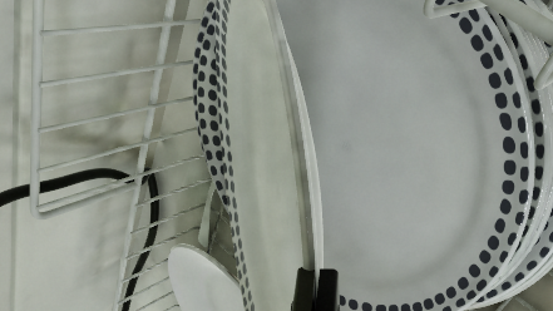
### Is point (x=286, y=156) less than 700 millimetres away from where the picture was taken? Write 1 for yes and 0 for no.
1

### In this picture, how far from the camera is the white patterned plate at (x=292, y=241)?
Roughly 294 millimetres

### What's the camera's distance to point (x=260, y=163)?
Roughly 376 millimetres

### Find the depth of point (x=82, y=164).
Roughly 549 millimetres

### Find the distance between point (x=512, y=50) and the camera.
Roughly 279 millimetres

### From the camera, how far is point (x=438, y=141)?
Roughly 326 millimetres

